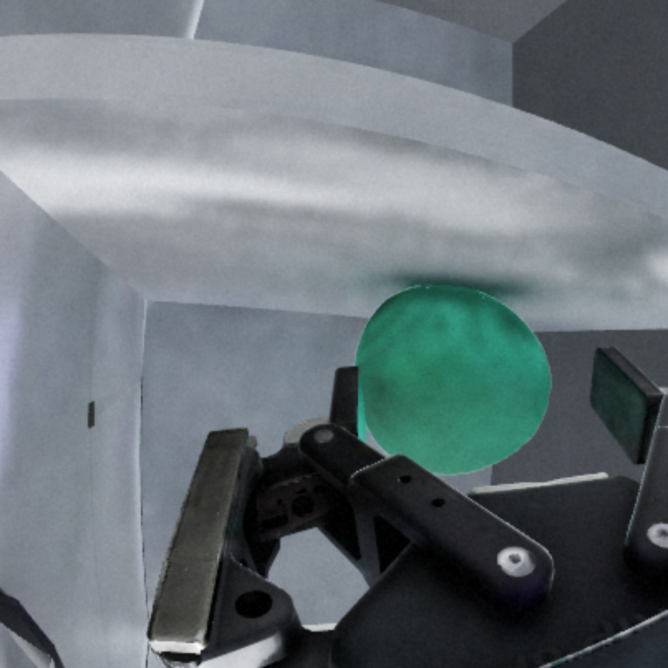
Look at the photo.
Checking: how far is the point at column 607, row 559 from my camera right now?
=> 7.2 centimeters
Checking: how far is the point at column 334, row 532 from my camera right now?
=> 11.8 centimeters
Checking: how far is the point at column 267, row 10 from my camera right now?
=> 31.9 centimeters
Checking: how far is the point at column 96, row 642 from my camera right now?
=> 14.1 centimeters
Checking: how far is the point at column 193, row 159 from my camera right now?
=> 7.2 centimeters
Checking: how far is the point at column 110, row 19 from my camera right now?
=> 11.3 centimeters
